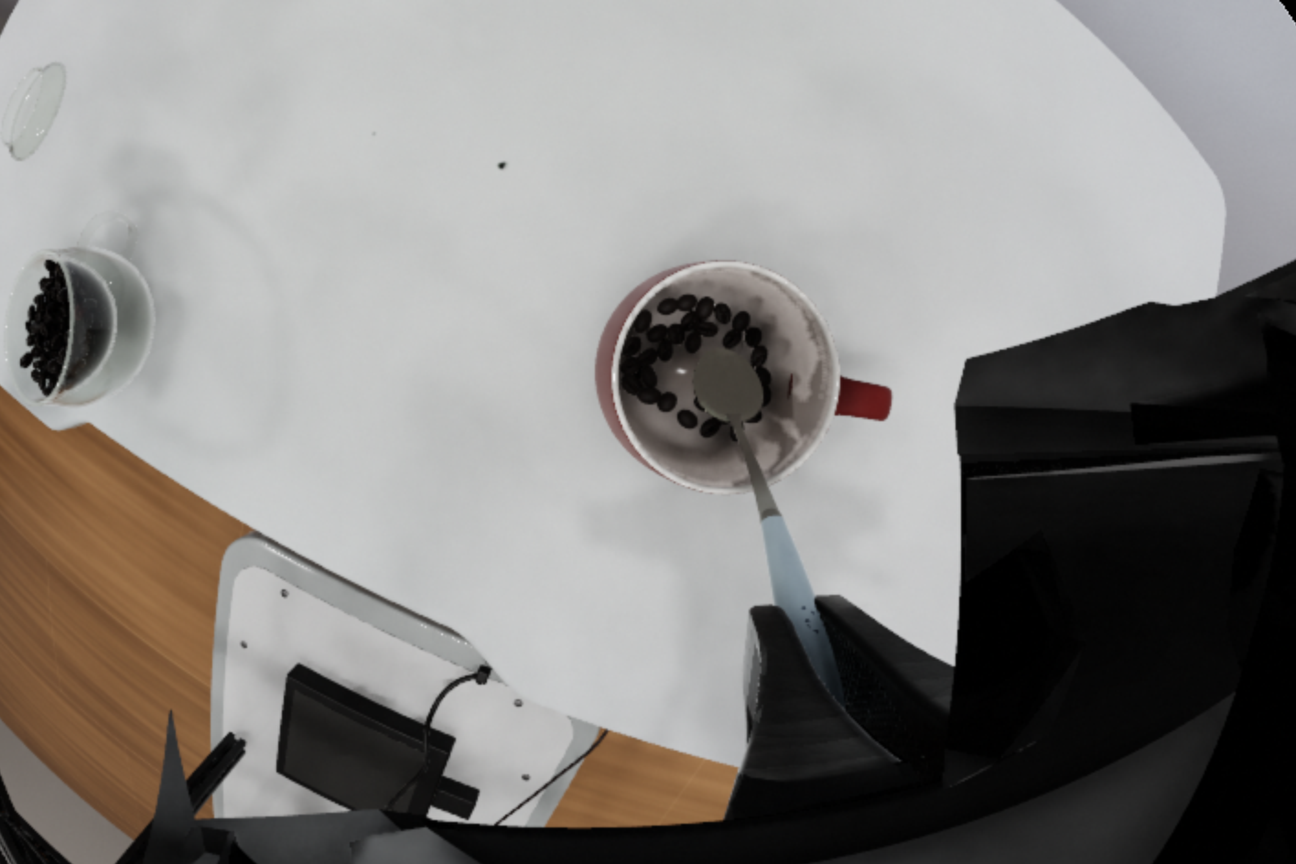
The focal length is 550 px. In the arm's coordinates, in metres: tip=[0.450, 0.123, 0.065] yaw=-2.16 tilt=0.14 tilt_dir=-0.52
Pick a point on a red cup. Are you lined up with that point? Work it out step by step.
Red cup: pixel (788, 324)
Going straight down, the gripper lands at: (702, 489)
Gap right in the picture ≈ 0.032 m
Gap up in the picture ≈ 0.080 m
Picture right, in the arm's axes = (cos(yaw), sin(yaw)) = (cos(-2.16), sin(-2.16)) = (-0.556, -0.831)
Picture up, in the arm's axes = (-sin(yaw), cos(yaw)) = (0.831, -0.556)
Move = gap right * picture right + gap up * picture up = 0.032 * (-0.556, -0.831) + 0.080 * (0.831, -0.556) = (0.049, -0.071) m
Goal = tip + move = (0.450, 0.123) + (0.049, -0.071) = (0.499, 0.052) m
Distance to move = sqrt(0.049^2 + (-0.071)^2) = 0.086 m
Lined up (within 0.02 m)? 0.086 >= 0.02, so no
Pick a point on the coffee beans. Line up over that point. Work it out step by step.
Coffee beans: pixel (654, 332)
Going straight down, the gripper lands at: (702, 489)
Gap right in the picture ≈ -0.024 m
Gap up in the picture ≈ 0.078 m
Picture right, in the arm's axes = (cos(yaw), sin(yaw)) = (cos(-2.16), sin(-2.16)) = (-0.556, -0.831)
Picture up, in the arm's axes = (-sin(yaw), cos(yaw)) = (0.831, -0.556)
Move = gap right * picture right + gap up * picture up = -0.024 * (-0.556, -0.831) + 0.078 * (0.831, -0.556) = (0.078, -0.023) m
Goal = tip + move = (0.450, 0.123) + (0.078, -0.023) = (0.528, 0.100) m
Distance to move = sqrt(0.078^2 + (-0.023)^2) = 0.081 m
Lined up already (within 0.02 m)? 0.081 >= 0.02, so no
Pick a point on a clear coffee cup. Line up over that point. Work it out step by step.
Clear coffee cup: pixel (127, 324)
Going straight down, the gripper lands at: (702, 489)
Gap right in the picture ≈ -0.315 m
Gap up in the picture ≈ 0.108 m
Picture right, in the arm's axes = (cos(yaw), sin(yaw)) = (cos(-2.16), sin(-2.16)) = (-0.556, -0.831)
Picture up, in the arm's axes = (-sin(yaw), cos(yaw)) = (0.831, -0.556)
Move = gap right * picture right + gap up * picture up = -0.315 * (-0.556, -0.831) + 0.108 * (0.831, -0.556) = (0.265, 0.202) m
Goal = tip + move = (0.450, 0.123) + (0.265, 0.202) = (0.715, 0.325) m
Distance to move = sqrt(0.265^2 + 0.202^2) = 0.333 m
Lined up already (within 0.02 m)? 0.333 >= 0.02, so no
